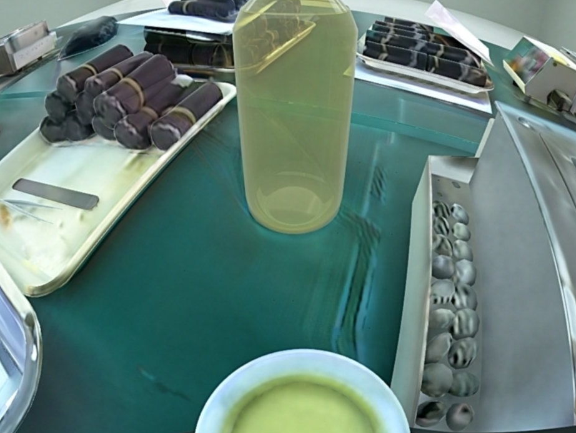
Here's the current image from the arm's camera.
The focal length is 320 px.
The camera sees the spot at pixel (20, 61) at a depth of 527 millimetres.
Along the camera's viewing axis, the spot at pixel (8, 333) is 140 millimetres out.
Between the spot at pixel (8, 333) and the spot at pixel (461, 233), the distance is 285 millimetres.
